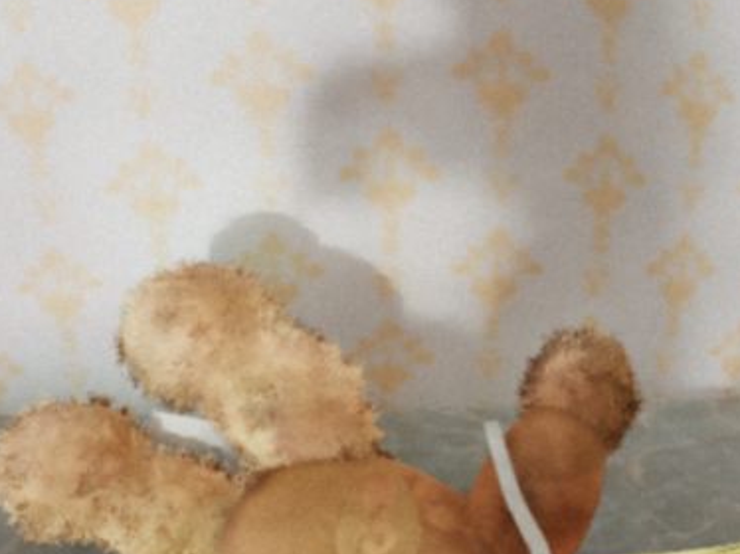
What's the z-distance of pixel [620, 16] from the camera? -> 38.6 cm.
How far away does pixel [653, 551] sit from the point where this was shot? -> 30.0 cm.
In three-dimensional space, how far apart are pixel [139, 521] and pixel [551, 473]? -> 15.0 cm.
Now find how far pixel [733, 151] is from pixel [620, 16]. -> 12.5 cm.
Pixel [531, 198] to pixel [428, 204], how far? -> 6.8 cm.
